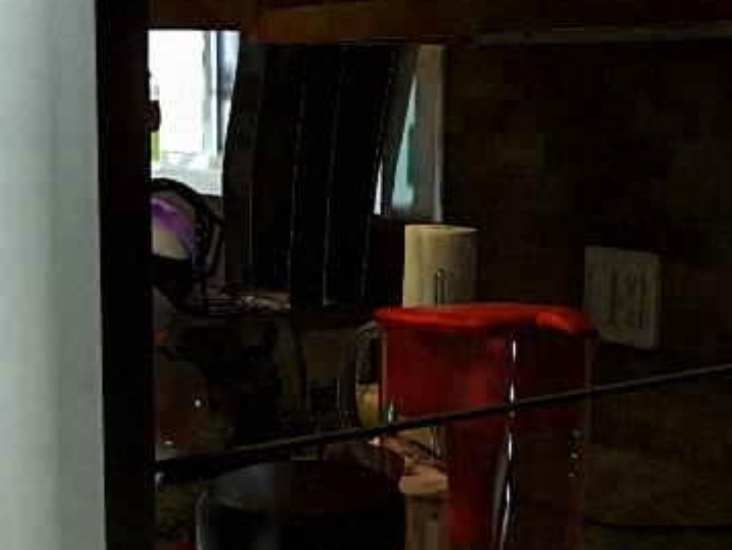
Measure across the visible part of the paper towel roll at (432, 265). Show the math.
Physical size ≈ 8.3 cm
Edge pixels: (404, 265), (476, 265)
Size in the image = 476 − 404 = 72 px
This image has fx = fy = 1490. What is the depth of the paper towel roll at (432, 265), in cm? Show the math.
Depth = focal length × physical size ÷ size in the image = 1490 × 8.3 ÷ 72 = 171.8 cm
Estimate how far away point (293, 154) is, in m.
2.29
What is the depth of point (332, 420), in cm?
202.2
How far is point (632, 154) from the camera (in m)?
1.79
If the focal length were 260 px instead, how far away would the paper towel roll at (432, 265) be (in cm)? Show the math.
Depth = focal length × physical size ÷ size in the image = 260 × 8.3 ÷ 72 = 30.0 cm
